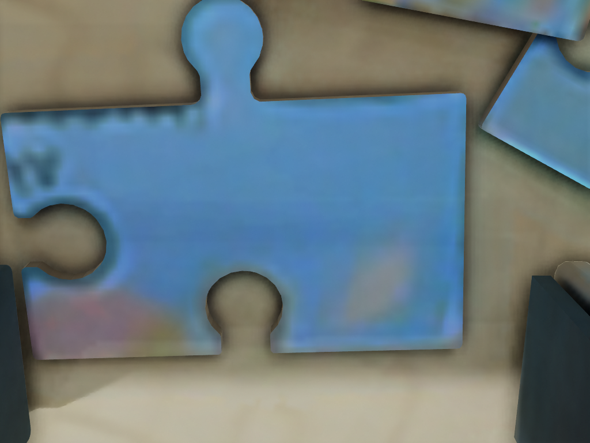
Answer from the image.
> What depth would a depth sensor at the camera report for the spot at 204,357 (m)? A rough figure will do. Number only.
0.08
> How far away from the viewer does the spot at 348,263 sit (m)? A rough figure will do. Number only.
0.08
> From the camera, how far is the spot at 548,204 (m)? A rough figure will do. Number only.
0.08
